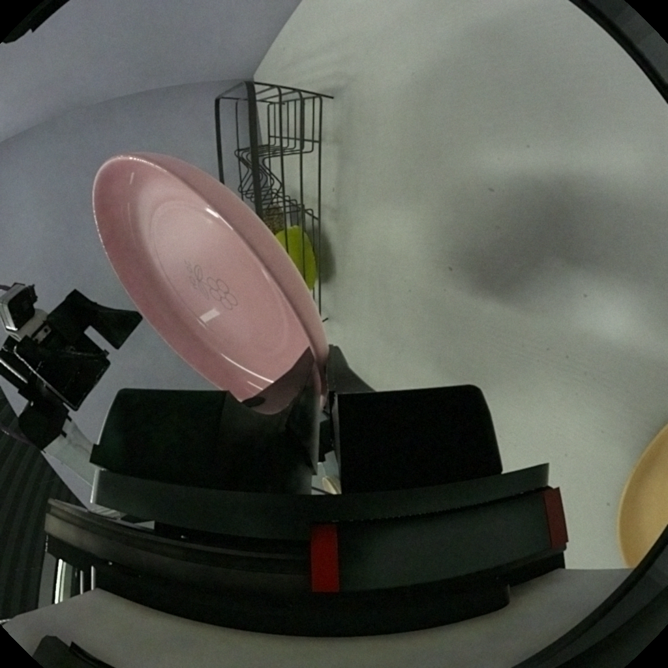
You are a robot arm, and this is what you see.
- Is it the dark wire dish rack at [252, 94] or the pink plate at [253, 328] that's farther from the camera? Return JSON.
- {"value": "dark wire dish rack"}
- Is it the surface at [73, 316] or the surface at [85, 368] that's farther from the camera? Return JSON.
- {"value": "surface at [73, 316]"}
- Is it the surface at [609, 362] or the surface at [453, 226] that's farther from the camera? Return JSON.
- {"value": "surface at [453, 226]"}
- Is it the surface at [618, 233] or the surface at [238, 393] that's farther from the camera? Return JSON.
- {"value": "surface at [238, 393]"}
